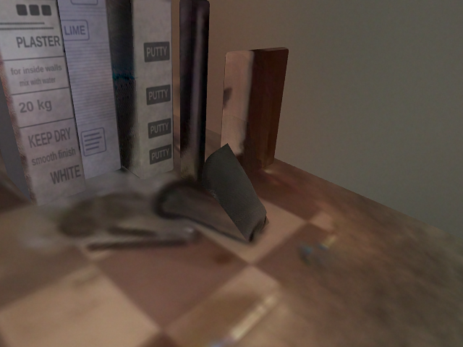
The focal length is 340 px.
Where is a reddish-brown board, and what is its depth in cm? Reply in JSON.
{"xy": [242, 108], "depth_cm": 126.0}
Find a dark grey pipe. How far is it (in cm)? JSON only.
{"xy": [234, 190], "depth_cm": 97.0}
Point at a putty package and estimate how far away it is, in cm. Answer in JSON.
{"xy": [148, 91], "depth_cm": 121.7}
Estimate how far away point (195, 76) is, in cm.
117.3
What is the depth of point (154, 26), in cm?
113.9
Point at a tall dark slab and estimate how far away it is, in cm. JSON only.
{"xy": [189, 20], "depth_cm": 108.5}
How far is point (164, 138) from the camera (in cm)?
134.8
